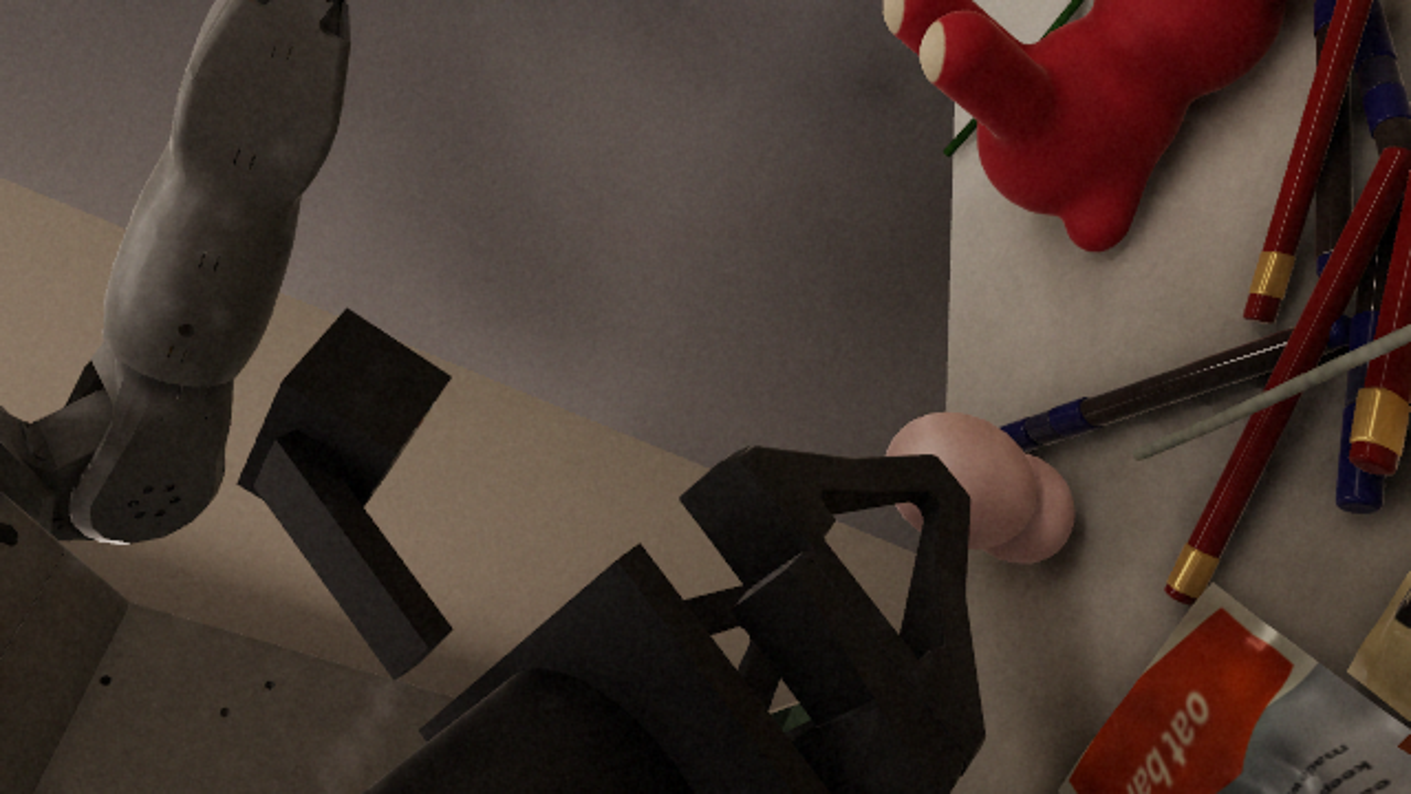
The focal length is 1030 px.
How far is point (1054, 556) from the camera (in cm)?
30.5
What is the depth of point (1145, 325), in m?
0.309
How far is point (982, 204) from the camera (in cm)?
41.9
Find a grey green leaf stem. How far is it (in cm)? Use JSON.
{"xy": [1312, 380], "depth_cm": 21.1}
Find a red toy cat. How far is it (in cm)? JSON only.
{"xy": [1103, 78], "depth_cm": 30.7}
